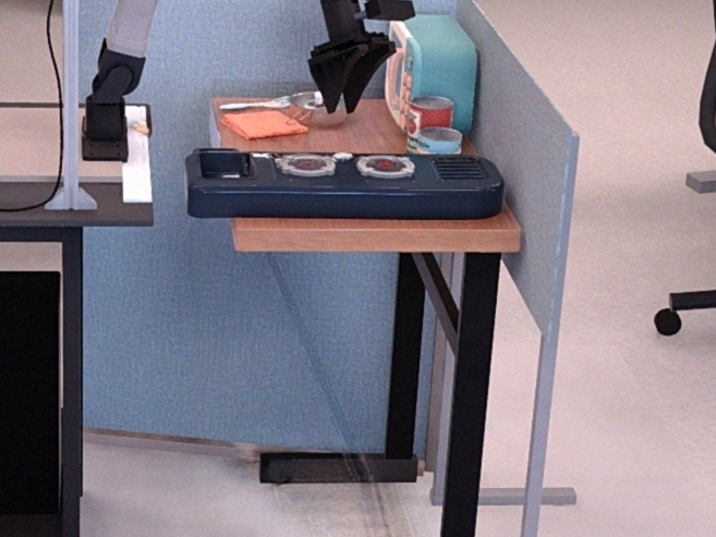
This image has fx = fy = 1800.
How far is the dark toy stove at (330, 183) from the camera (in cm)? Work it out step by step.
True size ≈ 44.9 cm
Endpoints: (184, 183), (505, 185)
Apparent size = √((505 − 184)² + (185 − 183)²) = 321 px
Distance = focal length × true size / apparent size = 1800 × 44.9 / 321 = 251.8 cm
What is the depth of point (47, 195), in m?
2.557
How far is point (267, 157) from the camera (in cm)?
259.1
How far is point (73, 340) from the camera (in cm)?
255.3
